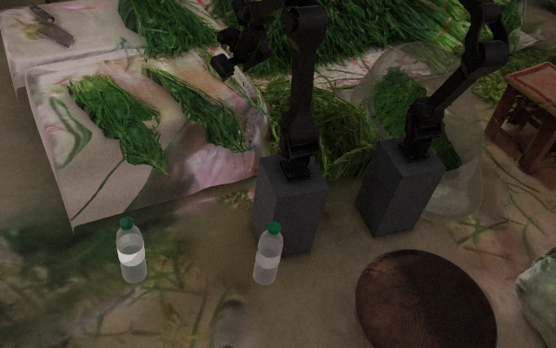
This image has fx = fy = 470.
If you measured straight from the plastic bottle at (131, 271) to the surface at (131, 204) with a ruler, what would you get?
Around 21 centimeters.

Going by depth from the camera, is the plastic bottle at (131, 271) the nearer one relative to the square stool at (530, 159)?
Yep.

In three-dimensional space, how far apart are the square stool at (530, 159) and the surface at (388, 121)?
Around 54 centimeters.

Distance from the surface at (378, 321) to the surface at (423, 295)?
Around 14 centimeters.

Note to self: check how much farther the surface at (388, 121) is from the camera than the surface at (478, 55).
Around 72 centimeters.

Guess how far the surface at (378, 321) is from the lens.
Around 104 centimeters.

